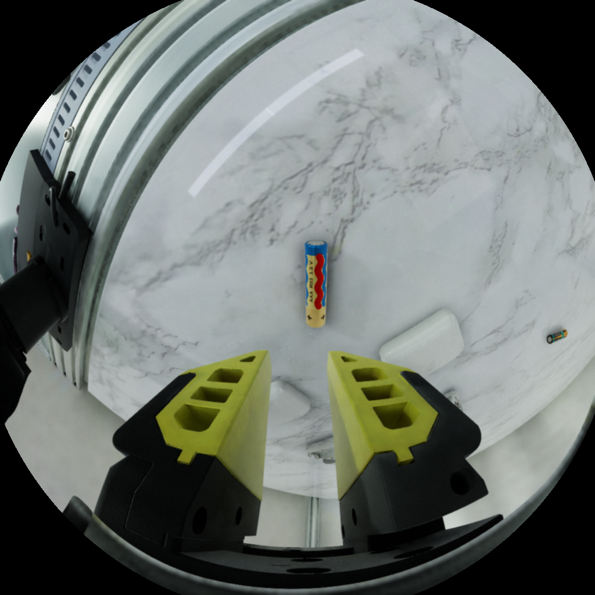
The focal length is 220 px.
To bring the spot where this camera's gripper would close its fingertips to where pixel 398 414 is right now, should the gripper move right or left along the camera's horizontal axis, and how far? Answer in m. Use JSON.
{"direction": "right", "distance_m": 0.027}

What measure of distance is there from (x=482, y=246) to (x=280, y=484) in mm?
526

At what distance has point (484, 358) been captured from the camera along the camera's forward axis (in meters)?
0.135

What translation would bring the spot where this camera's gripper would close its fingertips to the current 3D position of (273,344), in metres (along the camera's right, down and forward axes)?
(-0.016, 0.003, 0.036)

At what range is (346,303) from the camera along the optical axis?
0.380 feet

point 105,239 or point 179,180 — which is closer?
point 179,180

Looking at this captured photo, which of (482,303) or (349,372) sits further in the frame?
(482,303)

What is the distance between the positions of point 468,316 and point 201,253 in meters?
0.169

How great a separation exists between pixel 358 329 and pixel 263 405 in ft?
0.236

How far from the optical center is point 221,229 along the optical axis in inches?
3.90

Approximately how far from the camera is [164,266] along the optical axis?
11.1 centimetres

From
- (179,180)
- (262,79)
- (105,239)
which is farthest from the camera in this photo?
(105,239)

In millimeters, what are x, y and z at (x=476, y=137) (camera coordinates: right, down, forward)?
(90, -80, 63)

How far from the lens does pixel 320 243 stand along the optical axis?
0.093m

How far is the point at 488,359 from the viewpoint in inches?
5.36

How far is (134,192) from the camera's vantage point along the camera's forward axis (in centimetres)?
10.8

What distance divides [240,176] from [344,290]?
76 mm

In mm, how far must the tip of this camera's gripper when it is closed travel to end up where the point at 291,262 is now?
44

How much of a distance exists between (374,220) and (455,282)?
0.064 meters

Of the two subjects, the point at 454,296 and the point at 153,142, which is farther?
the point at 454,296

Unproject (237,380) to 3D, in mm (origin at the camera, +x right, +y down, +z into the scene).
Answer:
(-22, 30, 74)

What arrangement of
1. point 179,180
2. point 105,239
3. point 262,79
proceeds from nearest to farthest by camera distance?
point 262,79 → point 179,180 → point 105,239

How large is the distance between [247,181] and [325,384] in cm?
13.9

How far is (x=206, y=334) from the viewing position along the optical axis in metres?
0.134

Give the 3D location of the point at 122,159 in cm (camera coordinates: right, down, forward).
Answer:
(-10.7, -8.4, 8.5)

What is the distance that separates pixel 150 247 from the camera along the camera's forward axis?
0.105m

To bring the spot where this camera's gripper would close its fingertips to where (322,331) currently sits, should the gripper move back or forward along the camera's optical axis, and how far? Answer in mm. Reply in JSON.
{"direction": "forward", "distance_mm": 29}
